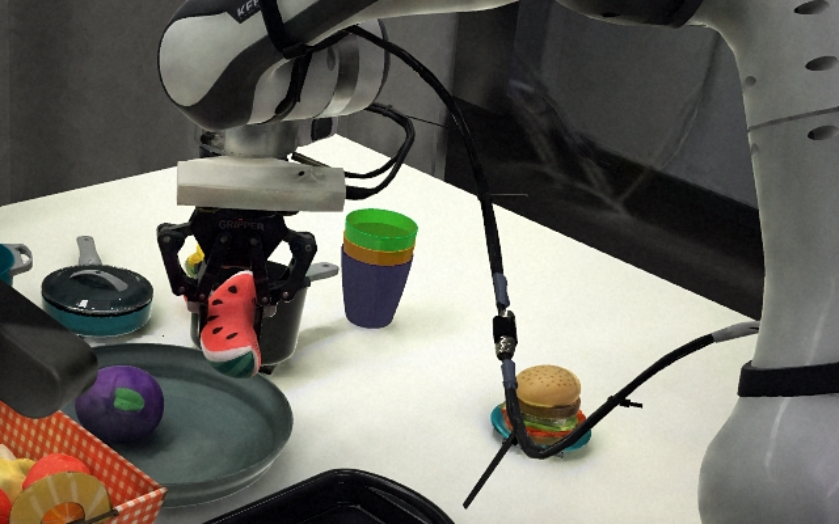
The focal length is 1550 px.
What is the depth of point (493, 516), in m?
1.365
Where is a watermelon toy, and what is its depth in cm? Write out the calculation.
Position in the image: (234, 355)
Edges: (203, 327), (252, 323)
Apparent span = sqrt((252 - 203)^2 + (327 - 323)^2) = 49 px
Actual span ≈ 4.3 cm
Distance from the camera = focal length * actual span / apparent span = 1550 * 4.3 / 49 = 136.0 cm
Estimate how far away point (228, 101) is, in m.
1.116
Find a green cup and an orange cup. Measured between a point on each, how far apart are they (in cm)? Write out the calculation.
Green cup: pixel (358, 231), depth ≈ 161.6 cm
Orange cup: pixel (370, 258), depth ≈ 162.2 cm
Difference in the image plane ≈ 3.1 cm
Depth difference = 162.2 - 161.6 = 0.6 cm
Total distance = sqrt(difference in the image plane^2 + depth difference^2) = sqrt(3.1^2 + 0.6^2) = 3.2 cm
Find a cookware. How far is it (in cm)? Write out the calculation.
Position in the image: (83, 282)
Edges: (41, 289), (153, 289)
Apparent span = 153 - 41 = 112 px
Actual span ≈ 11.3 cm
Distance from the camera = focal length * actual span / apparent span = 1550 * 11.3 / 112 = 156.4 cm
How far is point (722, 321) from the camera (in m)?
1.812
